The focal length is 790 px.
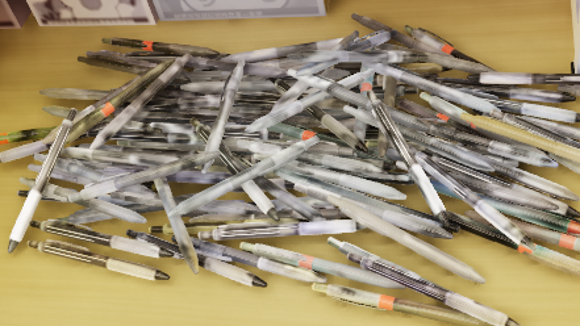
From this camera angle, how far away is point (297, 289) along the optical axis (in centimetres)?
62.6

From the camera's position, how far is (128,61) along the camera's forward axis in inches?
33.46

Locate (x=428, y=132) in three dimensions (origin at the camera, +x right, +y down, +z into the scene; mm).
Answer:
(122, -27, 694)

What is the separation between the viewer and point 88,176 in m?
0.73

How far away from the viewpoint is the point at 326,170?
671mm

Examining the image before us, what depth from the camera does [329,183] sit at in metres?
0.67

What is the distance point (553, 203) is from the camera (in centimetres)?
61.5

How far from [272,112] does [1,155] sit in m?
0.27

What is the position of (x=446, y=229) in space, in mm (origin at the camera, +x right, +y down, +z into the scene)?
(126, 53, 631)

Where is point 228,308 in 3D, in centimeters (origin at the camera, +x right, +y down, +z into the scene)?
(-4.9, 11.5, 62.7)

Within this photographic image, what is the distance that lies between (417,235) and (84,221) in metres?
0.29

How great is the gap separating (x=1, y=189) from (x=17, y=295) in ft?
0.44

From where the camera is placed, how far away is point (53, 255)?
27.52 inches

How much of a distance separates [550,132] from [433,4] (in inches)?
9.25

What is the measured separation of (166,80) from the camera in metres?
0.78

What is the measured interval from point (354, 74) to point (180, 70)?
0.18 metres

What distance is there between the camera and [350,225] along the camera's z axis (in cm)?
63.7

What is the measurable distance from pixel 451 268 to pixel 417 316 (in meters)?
0.04
